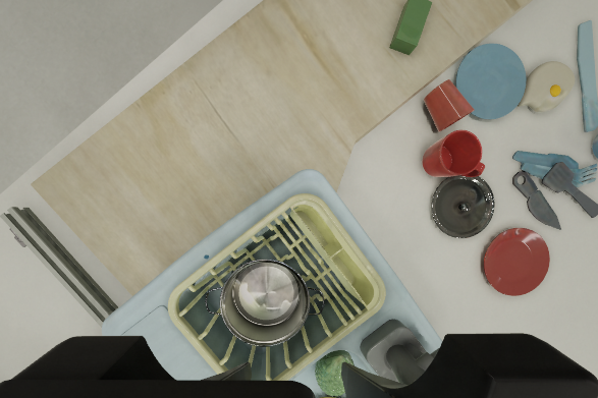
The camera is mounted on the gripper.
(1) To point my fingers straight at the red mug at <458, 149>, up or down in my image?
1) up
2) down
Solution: 1
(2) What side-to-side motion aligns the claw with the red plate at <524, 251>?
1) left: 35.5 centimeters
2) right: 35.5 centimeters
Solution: 2
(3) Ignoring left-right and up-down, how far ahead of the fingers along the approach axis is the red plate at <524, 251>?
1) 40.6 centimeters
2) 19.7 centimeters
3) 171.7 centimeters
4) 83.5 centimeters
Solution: 2
